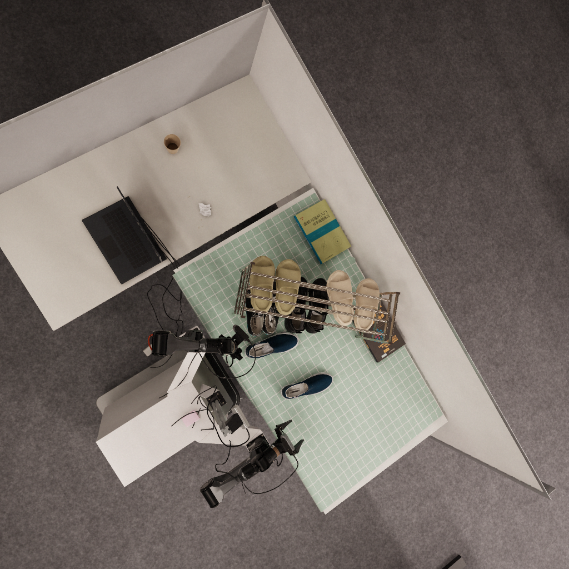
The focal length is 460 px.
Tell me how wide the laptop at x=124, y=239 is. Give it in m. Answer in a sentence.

To fit around the laptop at x=124, y=239, the fingers should spread 0.23 m.

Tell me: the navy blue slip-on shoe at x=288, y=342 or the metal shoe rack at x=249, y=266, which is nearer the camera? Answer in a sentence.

In the comparison between the navy blue slip-on shoe at x=288, y=342 and the metal shoe rack at x=249, y=266, the closer to the camera is the metal shoe rack.

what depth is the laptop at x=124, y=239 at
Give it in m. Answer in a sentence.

The laptop at x=124, y=239 is at a depth of 2.11 m.

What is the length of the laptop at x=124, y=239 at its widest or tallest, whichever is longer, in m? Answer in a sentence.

At full length, the laptop at x=124, y=239 measures close to 0.34 m.

